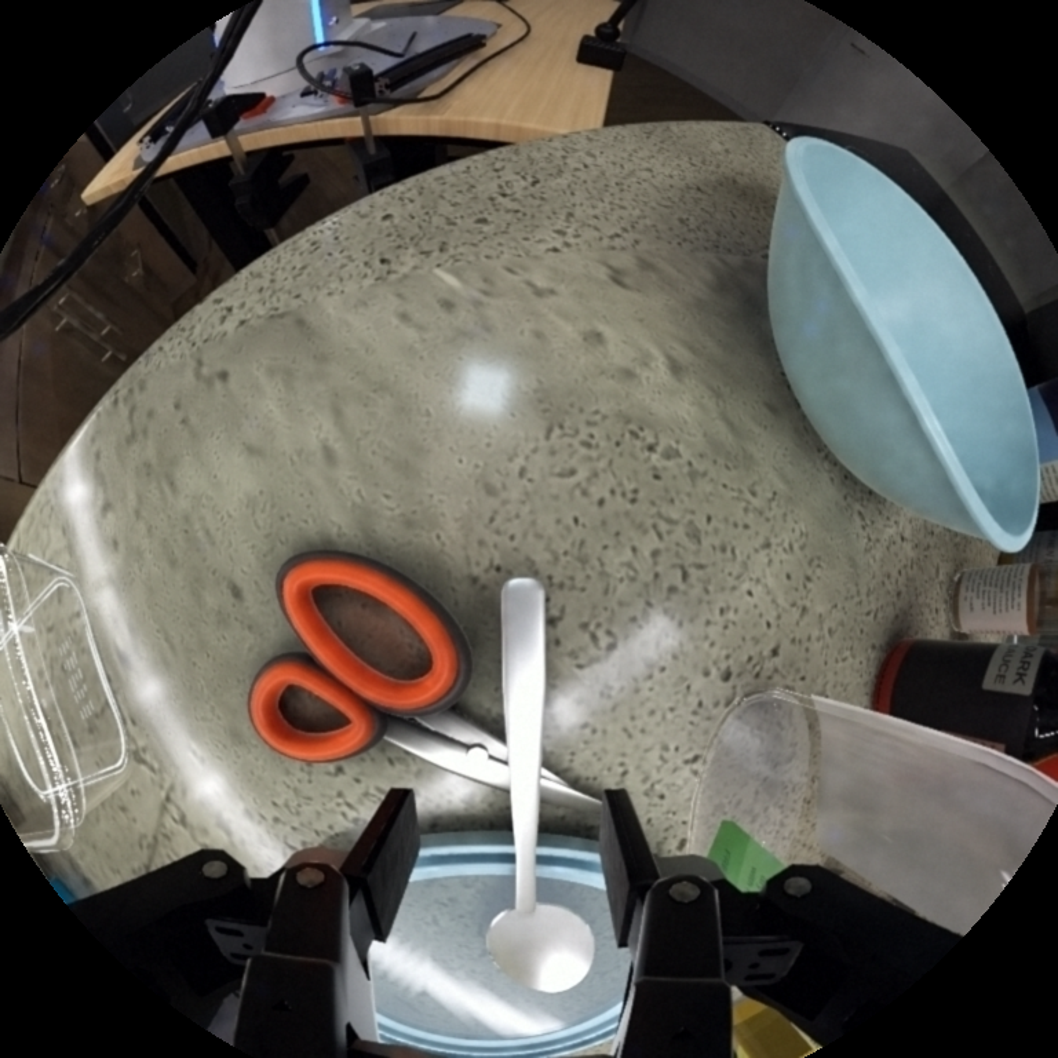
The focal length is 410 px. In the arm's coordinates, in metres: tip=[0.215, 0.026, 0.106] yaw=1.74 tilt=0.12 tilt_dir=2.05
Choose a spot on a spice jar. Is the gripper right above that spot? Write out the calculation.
Spice jar: pixel (980, 593)
Going straight down, the gripper lands at: (502, 776)
Error right in the image ≈ 0.263 m
Error up in the image ≈ 0.043 m
Image right, in the arm's axes = (cos(yaw), sin(yaw)) = (cos(1.74), sin(1.74)) = (-0.168, 0.986)
Image up, in the arm's axes = (-sin(yaw), cos(yaw)) = (-0.986, -0.168)
Move = error right × image right + error up × image up = 0.263 × (-0.168, 0.986) + 0.043 × (-0.986, -0.168) = (-0.087, 0.252) m
Goal = tip + move = (0.215, 0.026) + (-0.087, 0.252) = (0.128, 0.278) m
Length of the move = √((-0.087)² + 0.252²) = 0.267 m
Lined up (within 0.02 m)? 0.267 ≥ 0.02, so no
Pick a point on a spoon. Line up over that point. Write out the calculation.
Spoon: pixel (555, 941)
Going straight down, the gripper lands at: (502, 776)
Error right in the image ≈ 0.020 m
Error up in the image ≈ -0.088 m
Image right, in the arm's axes = (cos(yaw), sin(yaw)) = (cos(1.74), sin(1.74)) = (-0.168, 0.986)
Image up, in the arm's axes = (-sin(yaw), cos(yaw)) = (-0.986, -0.168)
Move = error right × image right + error up × image up = 0.020 × (-0.168, 0.986) + (-0.088) × (-0.986, -0.168) = (0.083, 0.035) m
Goal = tip + move = (0.215, 0.026) + (0.083, 0.035) = (0.298, 0.061) m
Length of the move = √(0.083² + 0.035²) = 0.090 m
Lined up before moving (within 0.02 m)? 0.090 ≥ 0.02, so no
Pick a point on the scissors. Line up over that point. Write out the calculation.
Scissors: pixel (325, 664)
Going straight down, the gripper lands at: (502, 776)
Error right in the image ≈ -0.051 m
Error up in the image ≈ 0.037 m
Image right, in the arm's axes = (cos(yaw), sin(yaw)) = (cos(1.74), sin(1.74)) = (-0.168, 0.986)
Image up, in the arm's axes = (-sin(yaw), cos(yaw)) = (-0.986, -0.168)
Move = error right × image right + error up × image up = -0.051 × (-0.168, 0.986) + 0.037 × (-0.986, -0.168) = (-0.028, -0.057) m
Goal = tip + move = (0.215, 0.026) + (-0.028, -0.057) = (0.187, -0.031) m
Length of the move = √((-0.028)² + (-0.057)²) = 0.064 m
Lined up before moving (within 0.02 m)? 0.064 ≥ 0.02, so no
